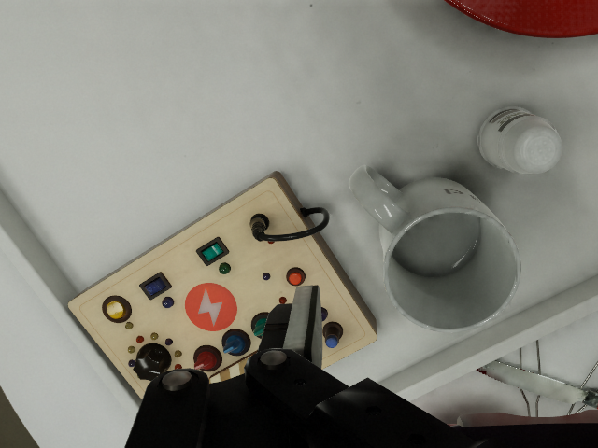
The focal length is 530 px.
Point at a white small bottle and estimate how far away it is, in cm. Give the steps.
Location: (509, 142)
Edges: (510, 171), (530, 112)
Apparent size = sqrt((530 - 510)^2 + (171 - 112)^2) = 62 px
Physical size ≈ 4.1 cm
Distance = focal length * physical size / apparent size = 530 * 4.1 / 62 = 35.0 cm
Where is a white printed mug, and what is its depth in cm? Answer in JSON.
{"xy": [438, 241], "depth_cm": 40.8}
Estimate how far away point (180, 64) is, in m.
0.390
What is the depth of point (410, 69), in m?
0.382
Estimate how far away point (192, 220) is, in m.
0.419
